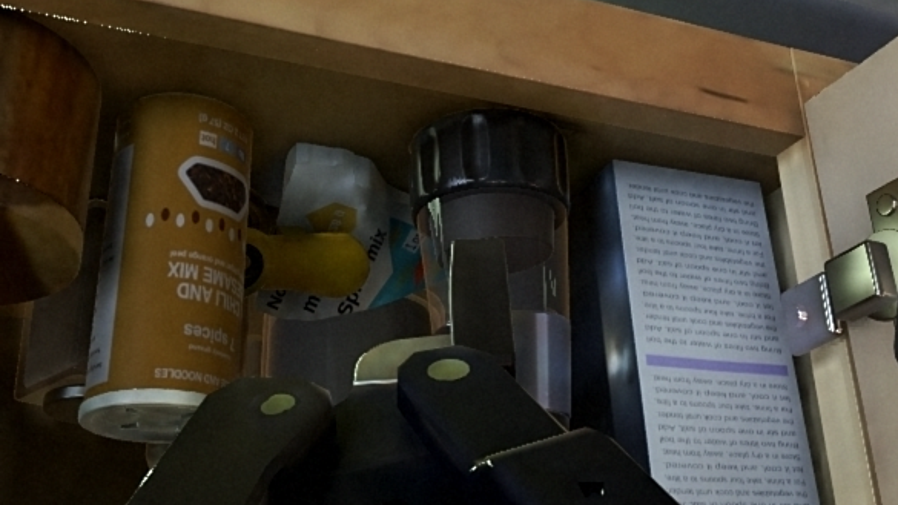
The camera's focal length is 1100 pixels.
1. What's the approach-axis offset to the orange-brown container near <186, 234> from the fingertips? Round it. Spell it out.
eighteen centimetres
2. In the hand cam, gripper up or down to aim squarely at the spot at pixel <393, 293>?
down
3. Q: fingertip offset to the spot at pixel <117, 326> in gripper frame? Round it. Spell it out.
fifteen centimetres to the left, nine centimetres down and fifteen centimetres forward
